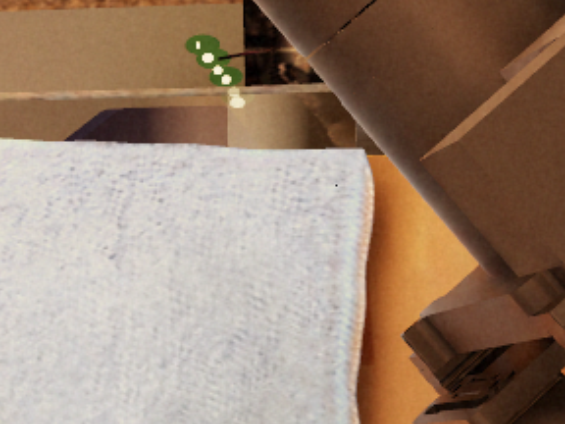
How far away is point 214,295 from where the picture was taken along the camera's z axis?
583 millimetres

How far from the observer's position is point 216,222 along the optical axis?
595mm

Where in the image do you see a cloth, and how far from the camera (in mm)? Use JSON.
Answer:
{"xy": [210, 362], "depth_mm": 572}

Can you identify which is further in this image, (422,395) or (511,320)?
(422,395)

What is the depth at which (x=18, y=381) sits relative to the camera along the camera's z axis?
56.6cm

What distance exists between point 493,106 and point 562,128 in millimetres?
11

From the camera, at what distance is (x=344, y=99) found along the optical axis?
18.46 inches

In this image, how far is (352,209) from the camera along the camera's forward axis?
59.7 cm

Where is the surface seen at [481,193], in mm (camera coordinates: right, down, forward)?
(31, -3, 380)

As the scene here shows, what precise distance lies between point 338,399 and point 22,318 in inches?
3.08

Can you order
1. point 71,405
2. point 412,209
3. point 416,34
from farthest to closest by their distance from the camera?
1. point 412,209
2. point 71,405
3. point 416,34

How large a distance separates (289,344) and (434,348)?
0.263 ft

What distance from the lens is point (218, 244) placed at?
591 mm

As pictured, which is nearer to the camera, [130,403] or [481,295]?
[481,295]

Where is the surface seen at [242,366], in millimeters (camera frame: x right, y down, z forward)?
(-9, 36, 572)

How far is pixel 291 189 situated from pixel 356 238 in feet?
0.070

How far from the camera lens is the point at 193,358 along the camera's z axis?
22.53 inches

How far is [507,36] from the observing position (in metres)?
0.447
